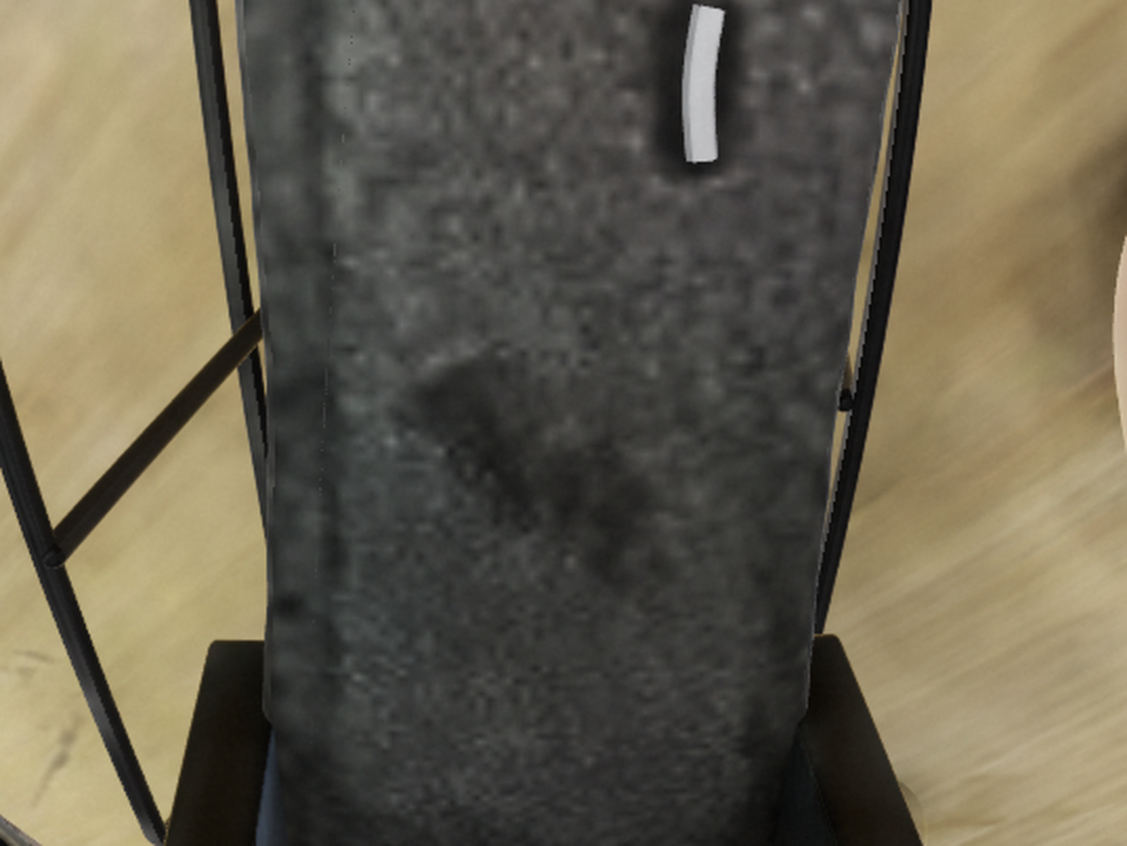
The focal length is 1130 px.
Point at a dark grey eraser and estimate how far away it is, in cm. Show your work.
Location: (641, 185)
Endpoints: (256, 257), (857, 265)
Size in pixels = √((857 − 256)² + (265 − 257)²) = 601 px
True size ≈ 4.3 cm
Depth = focal length × true size / size in pixels = 1130 × 4.3 / 601 = 8.1 cm
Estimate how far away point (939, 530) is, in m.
0.229
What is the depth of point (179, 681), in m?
0.312
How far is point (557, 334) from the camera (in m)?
0.079
